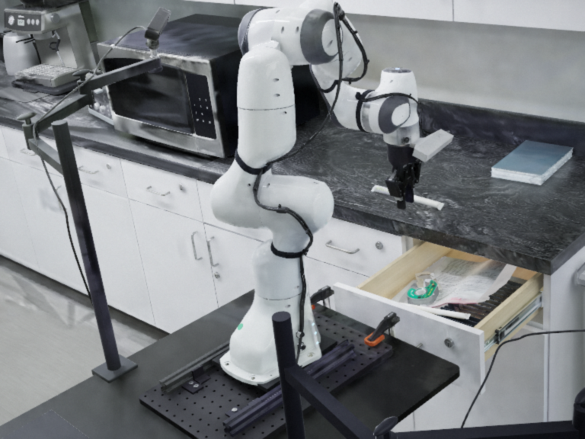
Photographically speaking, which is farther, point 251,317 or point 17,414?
point 17,414

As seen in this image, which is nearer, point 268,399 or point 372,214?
point 268,399

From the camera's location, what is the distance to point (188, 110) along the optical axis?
9.109 ft

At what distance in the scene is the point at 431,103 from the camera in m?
2.794

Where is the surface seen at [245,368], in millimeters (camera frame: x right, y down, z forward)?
(-95, 303, 1760)

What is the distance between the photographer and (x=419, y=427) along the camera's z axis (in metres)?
2.535

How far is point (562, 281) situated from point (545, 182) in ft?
1.244

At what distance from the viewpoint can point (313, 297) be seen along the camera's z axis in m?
2.023

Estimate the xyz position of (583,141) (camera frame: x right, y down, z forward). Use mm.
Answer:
(834, -224, 2476)

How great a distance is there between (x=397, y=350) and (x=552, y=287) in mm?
453

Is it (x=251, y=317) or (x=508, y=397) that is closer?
(x=251, y=317)

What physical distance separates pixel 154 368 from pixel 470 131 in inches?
53.02

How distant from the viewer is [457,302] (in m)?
2.068

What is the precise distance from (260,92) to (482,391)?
834 mm

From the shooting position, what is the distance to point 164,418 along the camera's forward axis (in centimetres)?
172.4

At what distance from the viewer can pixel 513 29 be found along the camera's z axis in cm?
251.0

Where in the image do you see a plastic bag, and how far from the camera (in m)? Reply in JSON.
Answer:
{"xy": [486, 278], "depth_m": 2.165}

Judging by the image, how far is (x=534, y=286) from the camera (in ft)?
6.750
